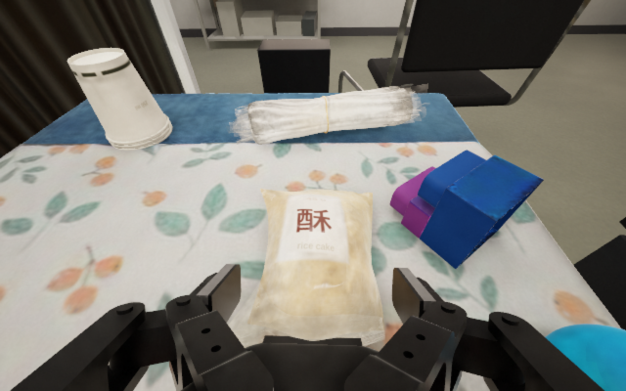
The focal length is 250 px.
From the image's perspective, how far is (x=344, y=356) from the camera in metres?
0.072

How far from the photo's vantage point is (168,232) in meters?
0.230

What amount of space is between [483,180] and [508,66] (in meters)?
0.873

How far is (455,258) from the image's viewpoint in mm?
194

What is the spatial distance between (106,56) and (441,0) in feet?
2.502

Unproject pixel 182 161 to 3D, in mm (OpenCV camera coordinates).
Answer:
(-155, -40, 297)

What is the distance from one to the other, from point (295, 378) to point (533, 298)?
8.05 inches

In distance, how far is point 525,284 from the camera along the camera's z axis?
0.189 metres

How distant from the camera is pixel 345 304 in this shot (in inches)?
5.61

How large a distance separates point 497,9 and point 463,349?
91.7 cm

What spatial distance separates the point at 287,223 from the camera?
183 mm

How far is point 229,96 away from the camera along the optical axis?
413 mm

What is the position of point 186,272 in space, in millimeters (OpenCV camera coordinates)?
(-102, 62, 202)

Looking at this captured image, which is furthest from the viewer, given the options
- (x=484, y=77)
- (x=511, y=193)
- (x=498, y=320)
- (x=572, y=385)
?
(x=484, y=77)

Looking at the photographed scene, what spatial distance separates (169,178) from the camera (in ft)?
0.915

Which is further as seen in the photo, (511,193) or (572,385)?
(511,193)

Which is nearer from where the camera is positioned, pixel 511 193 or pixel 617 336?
pixel 617 336
